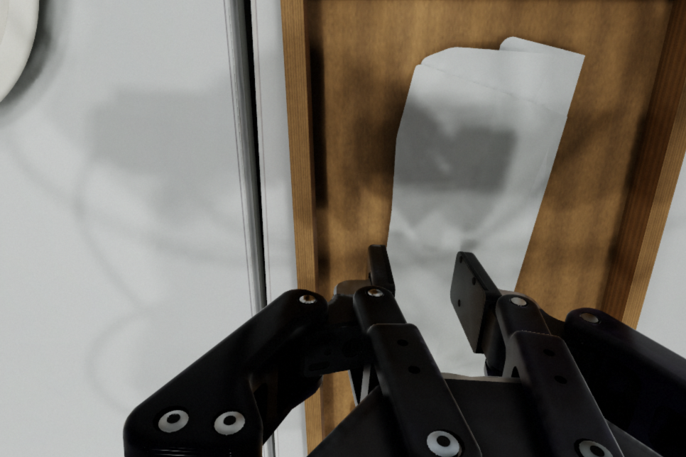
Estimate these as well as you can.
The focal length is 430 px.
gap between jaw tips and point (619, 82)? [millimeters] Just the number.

116

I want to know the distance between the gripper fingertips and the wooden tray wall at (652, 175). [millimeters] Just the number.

108

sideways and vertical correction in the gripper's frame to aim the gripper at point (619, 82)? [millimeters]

right by 87; up by 71

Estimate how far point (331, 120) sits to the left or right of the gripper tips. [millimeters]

left by 34

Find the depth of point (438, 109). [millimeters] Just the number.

176

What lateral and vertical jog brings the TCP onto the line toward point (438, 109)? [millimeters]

right by 10; up by 61

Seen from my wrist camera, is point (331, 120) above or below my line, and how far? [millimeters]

up by 56

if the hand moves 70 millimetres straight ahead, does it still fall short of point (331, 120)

No

